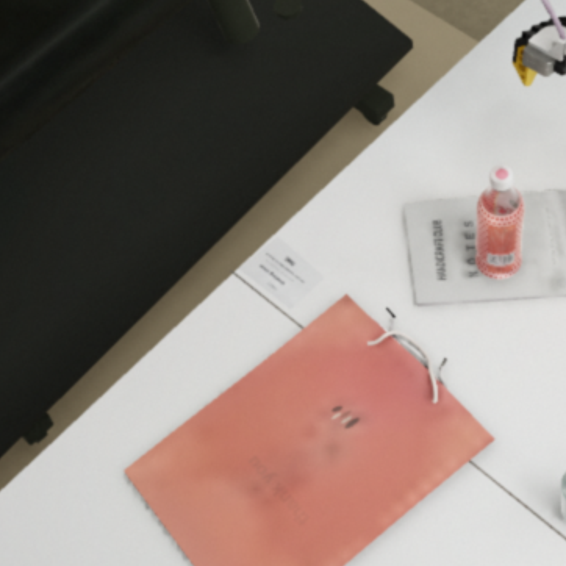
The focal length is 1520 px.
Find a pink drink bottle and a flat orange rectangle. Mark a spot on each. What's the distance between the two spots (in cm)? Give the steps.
Pink drink bottle: at (497, 263), depth ≈ 206.3 cm
Flat orange rectangle: at (360, 427), depth ≈ 198.9 cm
Offset across the image ≈ 28.2 cm
Depth offset = 206.3 - 198.9 = 7.4 cm
Straight-line distance = √(offset across the image² + depth offset²) = √(28.2² + 7.4²) = 29.2 cm
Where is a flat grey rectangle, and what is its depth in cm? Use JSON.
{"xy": [455, 222], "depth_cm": 216.8}
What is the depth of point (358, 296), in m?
2.130
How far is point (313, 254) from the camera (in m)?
2.184
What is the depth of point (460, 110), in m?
2.302
